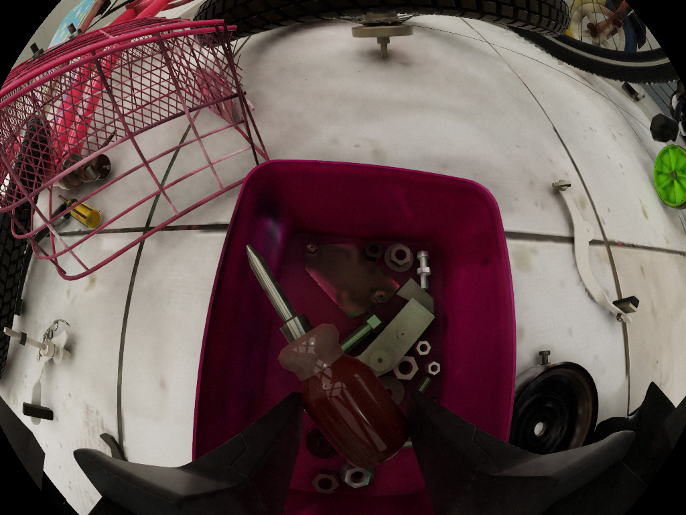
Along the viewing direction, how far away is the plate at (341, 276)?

7.0 inches.

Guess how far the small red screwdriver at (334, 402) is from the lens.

2.9 inches.

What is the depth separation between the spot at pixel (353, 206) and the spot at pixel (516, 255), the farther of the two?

1.1 inches.

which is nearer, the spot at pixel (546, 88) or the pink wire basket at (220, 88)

The pink wire basket at (220, 88).

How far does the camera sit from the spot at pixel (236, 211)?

4.9 inches.

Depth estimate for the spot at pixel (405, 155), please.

8.9 inches.

